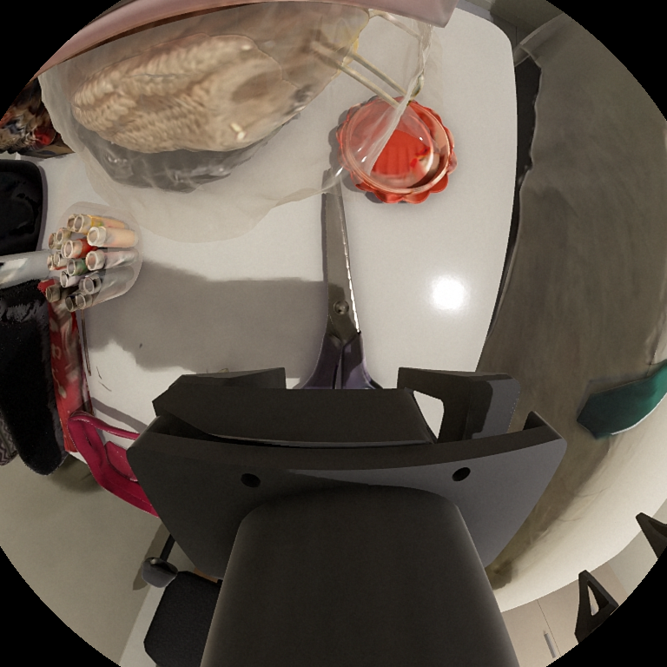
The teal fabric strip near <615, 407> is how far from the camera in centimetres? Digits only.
23.4
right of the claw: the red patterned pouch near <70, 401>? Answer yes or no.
no
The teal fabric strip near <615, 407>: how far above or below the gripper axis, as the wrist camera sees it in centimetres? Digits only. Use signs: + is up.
-10.4
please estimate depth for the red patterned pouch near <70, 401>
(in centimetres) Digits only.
18.2
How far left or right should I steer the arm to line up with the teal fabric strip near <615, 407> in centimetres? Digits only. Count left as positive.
-40.7
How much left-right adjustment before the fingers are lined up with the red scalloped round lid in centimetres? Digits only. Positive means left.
-3.6
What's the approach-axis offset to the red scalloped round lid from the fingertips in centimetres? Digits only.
4.6
